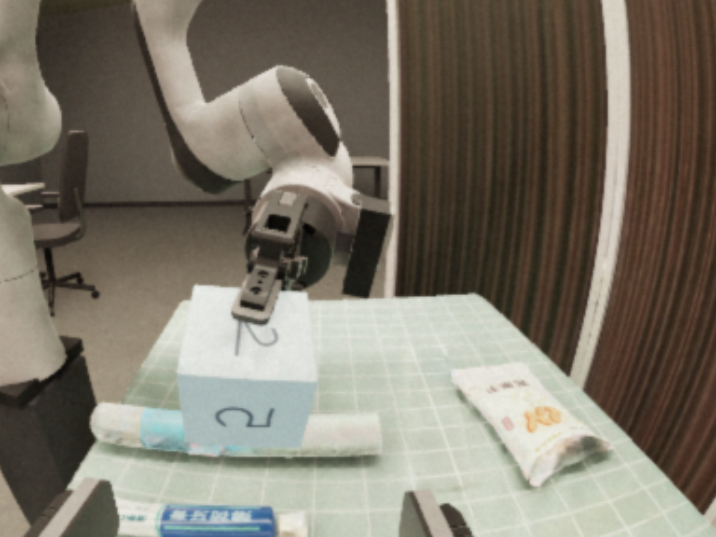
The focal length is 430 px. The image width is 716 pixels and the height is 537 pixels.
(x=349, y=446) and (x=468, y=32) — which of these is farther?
(x=468, y=32)

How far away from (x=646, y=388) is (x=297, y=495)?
0.64 meters

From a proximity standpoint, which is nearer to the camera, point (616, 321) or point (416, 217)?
point (616, 321)

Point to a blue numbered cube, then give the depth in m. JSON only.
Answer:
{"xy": [232, 385], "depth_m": 0.198}

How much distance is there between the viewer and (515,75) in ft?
2.76

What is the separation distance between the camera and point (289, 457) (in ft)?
1.33

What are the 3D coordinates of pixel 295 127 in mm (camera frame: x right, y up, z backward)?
(-58, 134, -385)

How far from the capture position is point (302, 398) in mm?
212

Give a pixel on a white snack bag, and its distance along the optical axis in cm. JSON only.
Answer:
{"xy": [545, 440], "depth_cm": 37.4}

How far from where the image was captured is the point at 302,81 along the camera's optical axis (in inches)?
15.12

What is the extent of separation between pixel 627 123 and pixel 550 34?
9.98 inches

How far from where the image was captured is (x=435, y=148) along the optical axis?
1.00m

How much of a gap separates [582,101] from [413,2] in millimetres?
482

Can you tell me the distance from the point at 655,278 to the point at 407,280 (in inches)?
25.38

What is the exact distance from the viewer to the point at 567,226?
0.88 meters

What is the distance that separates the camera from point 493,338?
0.67m

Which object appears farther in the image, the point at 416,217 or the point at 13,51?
the point at 416,217

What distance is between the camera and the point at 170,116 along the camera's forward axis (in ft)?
1.31

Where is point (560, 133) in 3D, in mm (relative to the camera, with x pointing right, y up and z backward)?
(451, 276, -827)
